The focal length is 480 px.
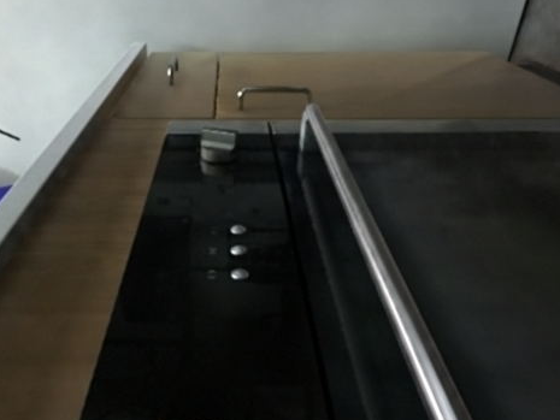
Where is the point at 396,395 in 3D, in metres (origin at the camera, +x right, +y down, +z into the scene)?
(0.057, 0.096, 0.255)

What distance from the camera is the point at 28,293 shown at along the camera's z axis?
333mm

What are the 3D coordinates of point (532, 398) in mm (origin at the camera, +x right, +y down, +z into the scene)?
(124, 97, 262)

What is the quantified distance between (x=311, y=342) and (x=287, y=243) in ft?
0.345

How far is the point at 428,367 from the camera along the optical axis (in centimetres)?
21.5

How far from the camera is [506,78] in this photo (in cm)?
95.1

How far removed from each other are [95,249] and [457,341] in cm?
27.8

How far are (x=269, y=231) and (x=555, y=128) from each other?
421mm

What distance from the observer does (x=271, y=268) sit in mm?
342

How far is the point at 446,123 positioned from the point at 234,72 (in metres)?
0.443

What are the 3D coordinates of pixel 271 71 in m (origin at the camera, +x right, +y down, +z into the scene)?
(-0.028, -0.259, 0.950)

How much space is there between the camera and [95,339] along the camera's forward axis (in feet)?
0.981

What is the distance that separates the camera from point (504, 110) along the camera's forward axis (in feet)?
2.574

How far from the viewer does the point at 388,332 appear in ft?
0.972

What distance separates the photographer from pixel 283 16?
1.150 m

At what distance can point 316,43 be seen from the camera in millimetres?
1188

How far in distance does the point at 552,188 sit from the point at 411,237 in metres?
0.174
